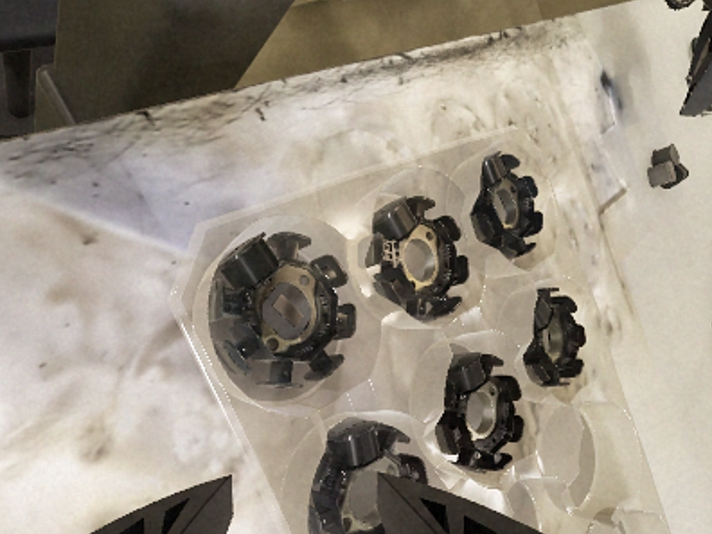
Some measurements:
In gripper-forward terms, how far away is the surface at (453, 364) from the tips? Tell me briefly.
0.185 meters in the pointing direction.
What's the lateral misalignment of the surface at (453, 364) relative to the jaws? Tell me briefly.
0.108 meters to the right, roughly.
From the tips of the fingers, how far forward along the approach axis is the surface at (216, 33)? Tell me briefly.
Around 0.190 meters forward.
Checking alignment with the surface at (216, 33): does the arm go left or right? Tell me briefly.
For the surface at (216, 33), it's left.
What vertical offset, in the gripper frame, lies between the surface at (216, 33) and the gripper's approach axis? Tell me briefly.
0.198 meters up.
